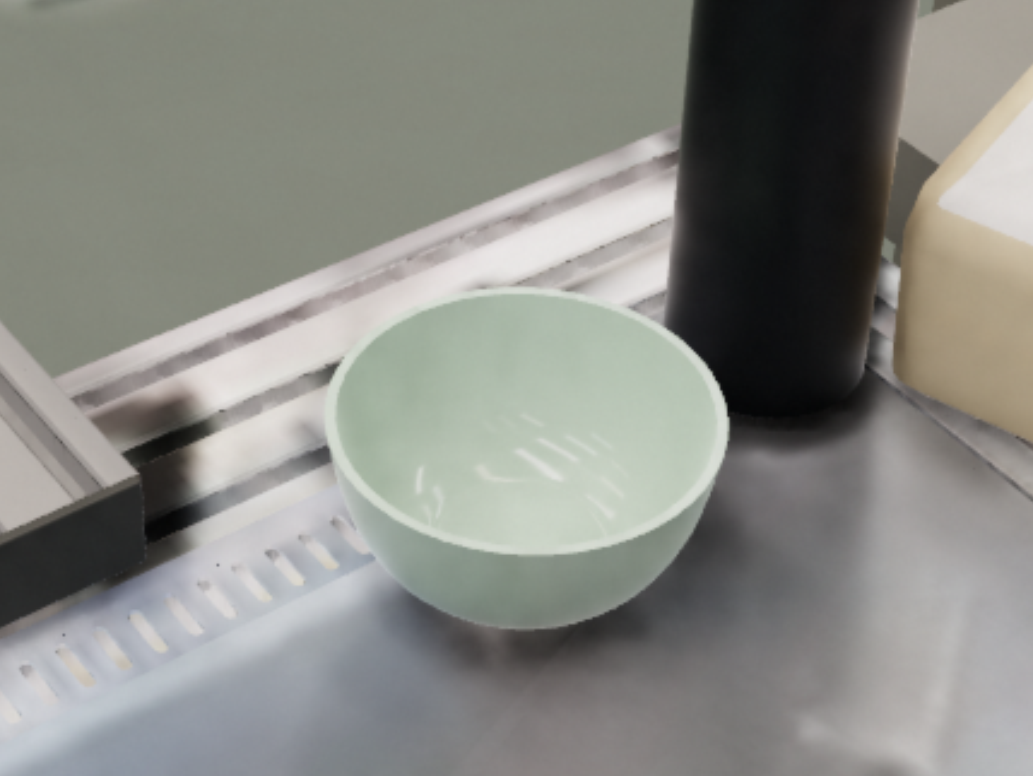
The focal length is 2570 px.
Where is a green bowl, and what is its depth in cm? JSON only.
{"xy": [461, 495], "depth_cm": 74.1}
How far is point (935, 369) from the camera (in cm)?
78.3
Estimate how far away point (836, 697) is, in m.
0.69
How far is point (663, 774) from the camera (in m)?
0.67
